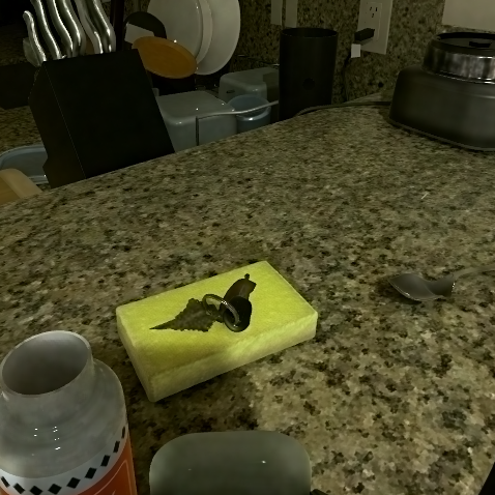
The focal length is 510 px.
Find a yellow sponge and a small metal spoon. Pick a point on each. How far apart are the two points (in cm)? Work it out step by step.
Yellow sponge: at (211, 356), depth ~ 29.9 cm
Small metal spoon: at (435, 289), depth ~ 37.9 cm
Gap in the image plane ~ 16.4 cm
Depth gap = 37.9 - 29.9 = 8.0 cm
Total distance = sqrt(gap in the image plane**2 + depth gap**2) = sqrt(16.4**2 + 8.0**2) = 18.2 cm
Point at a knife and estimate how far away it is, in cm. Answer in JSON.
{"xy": [56, 15], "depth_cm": 64.9}
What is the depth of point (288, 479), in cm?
13.2
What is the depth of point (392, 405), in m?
0.289
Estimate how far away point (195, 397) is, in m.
0.294
